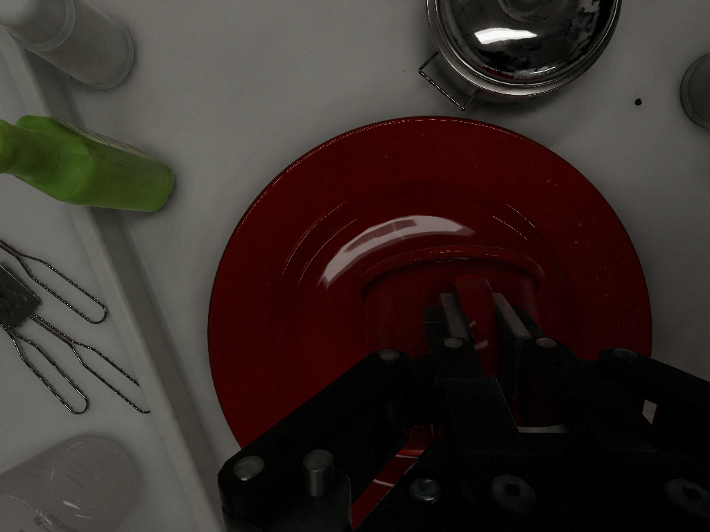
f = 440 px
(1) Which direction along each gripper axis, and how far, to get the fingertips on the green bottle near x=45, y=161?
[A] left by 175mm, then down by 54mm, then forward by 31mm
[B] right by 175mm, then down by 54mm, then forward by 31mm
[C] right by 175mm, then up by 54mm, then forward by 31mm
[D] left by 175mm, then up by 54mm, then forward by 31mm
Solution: [D] left by 175mm, then up by 54mm, then forward by 31mm
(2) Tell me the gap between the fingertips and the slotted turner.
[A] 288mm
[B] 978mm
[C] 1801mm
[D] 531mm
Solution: [A] 288mm
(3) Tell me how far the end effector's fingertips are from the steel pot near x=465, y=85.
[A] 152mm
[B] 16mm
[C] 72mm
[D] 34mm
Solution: [A] 152mm
